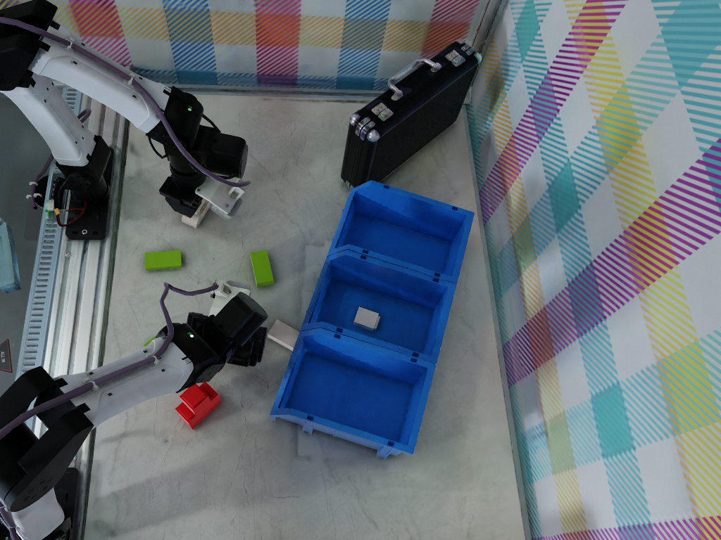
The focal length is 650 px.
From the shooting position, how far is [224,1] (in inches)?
48.90

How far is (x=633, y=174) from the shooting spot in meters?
0.820

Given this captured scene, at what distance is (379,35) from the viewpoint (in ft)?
4.424

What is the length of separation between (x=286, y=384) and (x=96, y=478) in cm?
33.6

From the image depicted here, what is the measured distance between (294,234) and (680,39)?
2.462ft

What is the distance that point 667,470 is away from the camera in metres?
0.752

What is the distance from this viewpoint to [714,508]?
0.672m

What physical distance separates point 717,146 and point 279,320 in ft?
2.514

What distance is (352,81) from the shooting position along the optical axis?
4.836 ft

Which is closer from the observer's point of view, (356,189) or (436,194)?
(356,189)

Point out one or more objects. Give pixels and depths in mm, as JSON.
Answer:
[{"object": "green toy brick", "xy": [258, 266], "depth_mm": 1203}, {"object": "small white toy brick", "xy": [372, 319], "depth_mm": 1192}, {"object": "blue container", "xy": [359, 280], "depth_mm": 1206}, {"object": "white block", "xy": [288, 341], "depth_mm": 1149}, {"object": "red toy brick", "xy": [201, 399], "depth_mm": 1017}, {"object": "blue bin", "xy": [354, 378], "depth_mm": 1158}]

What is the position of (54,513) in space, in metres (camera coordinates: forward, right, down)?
(0.848, -0.399, 0.318)

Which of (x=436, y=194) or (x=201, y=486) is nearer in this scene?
(x=201, y=486)

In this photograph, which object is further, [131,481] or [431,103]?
[431,103]

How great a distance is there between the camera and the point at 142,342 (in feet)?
3.751

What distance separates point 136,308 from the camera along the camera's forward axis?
1.168 meters

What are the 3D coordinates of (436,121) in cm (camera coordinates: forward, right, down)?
(131.0, 15.4, -29.8)

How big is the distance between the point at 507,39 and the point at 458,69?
136mm
